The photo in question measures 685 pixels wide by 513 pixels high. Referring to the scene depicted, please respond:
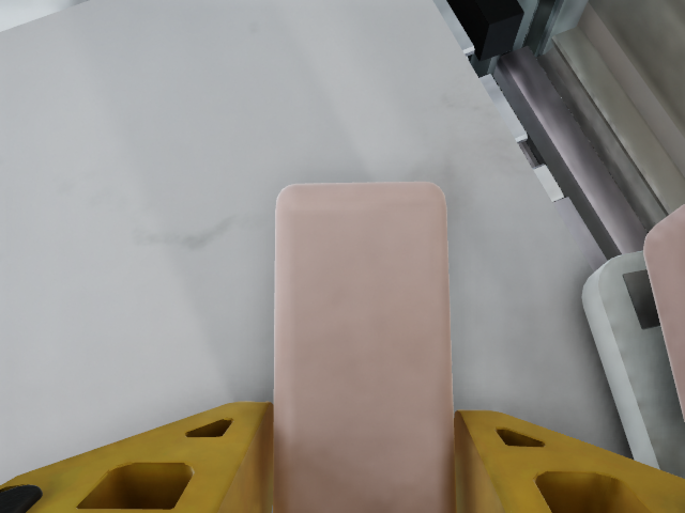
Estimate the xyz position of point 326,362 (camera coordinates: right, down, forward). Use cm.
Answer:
(-0.2, 1.4, 8.3)

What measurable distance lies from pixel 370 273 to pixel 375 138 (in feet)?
0.203

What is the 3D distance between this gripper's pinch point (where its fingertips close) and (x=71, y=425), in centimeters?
6.2

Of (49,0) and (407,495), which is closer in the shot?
(407,495)

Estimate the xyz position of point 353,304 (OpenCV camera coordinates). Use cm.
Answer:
(0.2, 0.7, 8.4)

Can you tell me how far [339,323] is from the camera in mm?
83

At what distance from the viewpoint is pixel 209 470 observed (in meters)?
0.070

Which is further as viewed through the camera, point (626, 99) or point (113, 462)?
point (626, 99)

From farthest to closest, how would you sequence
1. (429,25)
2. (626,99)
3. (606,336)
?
(626,99)
(429,25)
(606,336)

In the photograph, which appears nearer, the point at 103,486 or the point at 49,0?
the point at 103,486

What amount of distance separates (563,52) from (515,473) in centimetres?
16.1

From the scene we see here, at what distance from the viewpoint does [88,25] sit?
153mm

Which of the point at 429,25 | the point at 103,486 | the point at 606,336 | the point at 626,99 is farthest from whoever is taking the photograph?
the point at 626,99

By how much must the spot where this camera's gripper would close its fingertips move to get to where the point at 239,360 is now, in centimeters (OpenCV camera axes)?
(-2.4, -0.6, 2.7)

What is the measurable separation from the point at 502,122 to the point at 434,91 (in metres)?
0.017

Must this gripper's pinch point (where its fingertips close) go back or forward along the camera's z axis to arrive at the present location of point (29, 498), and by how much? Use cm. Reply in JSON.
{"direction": "back", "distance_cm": 3.3}

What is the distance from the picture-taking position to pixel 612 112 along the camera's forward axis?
0.609 ft

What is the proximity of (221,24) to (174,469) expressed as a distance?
0.115 meters

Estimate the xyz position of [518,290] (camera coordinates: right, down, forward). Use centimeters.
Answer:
(3.6, 0.7, 12.5)

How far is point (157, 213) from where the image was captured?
0.135m

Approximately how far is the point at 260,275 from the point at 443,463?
0.062 meters

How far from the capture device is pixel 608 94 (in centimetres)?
18.8

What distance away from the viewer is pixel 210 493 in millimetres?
65

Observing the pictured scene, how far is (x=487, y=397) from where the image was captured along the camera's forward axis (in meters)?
0.118

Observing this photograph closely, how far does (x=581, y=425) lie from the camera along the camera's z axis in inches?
4.56

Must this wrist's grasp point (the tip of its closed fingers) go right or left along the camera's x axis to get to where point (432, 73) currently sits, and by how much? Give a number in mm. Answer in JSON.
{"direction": "right", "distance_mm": 18}

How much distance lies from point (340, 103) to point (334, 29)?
0.021m
